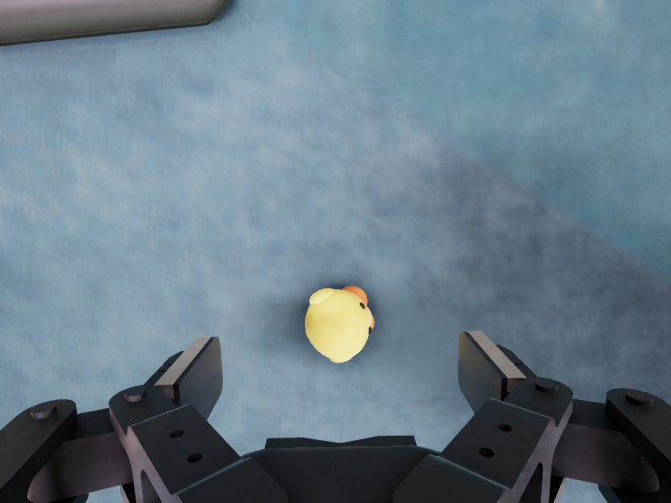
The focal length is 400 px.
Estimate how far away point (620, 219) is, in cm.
19.3
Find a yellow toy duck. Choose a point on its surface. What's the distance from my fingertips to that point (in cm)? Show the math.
Where the fingertips would meet: at (339, 352), depth: about 15.1 cm
Yellow toy duck: at (331, 310), depth: about 17.6 cm
Forward = object depth - fingertip depth = 17.6 - 15.1 = 2.5 cm
Right of the fingertips: about -0.3 cm
Down from the fingertips: about -1.2 cm
Distance = sqrt(forward^2 + right^2 + down^2) = sqrt(2.5^2 + (-0.3)^2 + (-1.2)^2) = 2.8 cm
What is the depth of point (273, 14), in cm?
17.9
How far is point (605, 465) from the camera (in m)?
0.09
